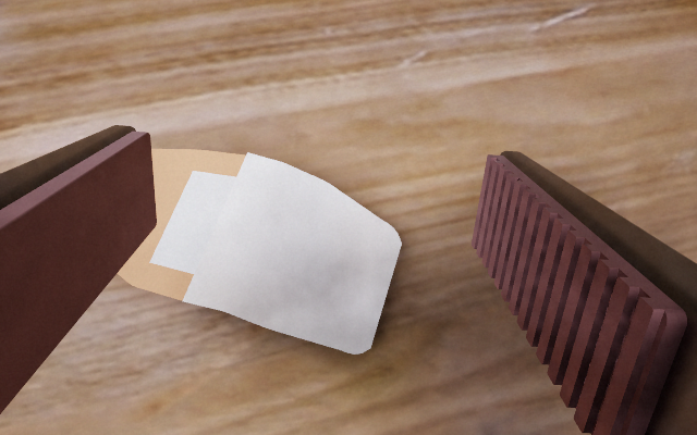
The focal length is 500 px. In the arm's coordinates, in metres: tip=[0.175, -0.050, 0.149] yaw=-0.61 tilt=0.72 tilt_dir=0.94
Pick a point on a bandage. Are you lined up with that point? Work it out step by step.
Bandage: at (236, 251)
Spot straight below the gripper: (314, 248)
Gap right in the picture: about -0.024 m
Gap up in the picture: about -0.003 m
Picture right, in the arm's axes = (cos(yaw), sin(yaw)) = (cos(-0.61), sin(-0.61)) = (0.820, -0.573)
Picture up, in the arm's axes = (-sin(yaw), cos(yaw)) = (0.573, 0.820)
Move = gap right * picture right + gap up * picture up = -0.024 * (0.820, -0.573) + (-0.003) * (0.573, 0.820) = (-0.021, 0.011) m
Target = tip + move = (0.175, -0.050) + (-0.021, 0.011) = (0.154, -0.039) m
Length of the move = sqrt((-0.021)^2 + 0.011^2) = 0.024 m
Lined up (within 0.02 m)? 0.024 >= 0.02, so no
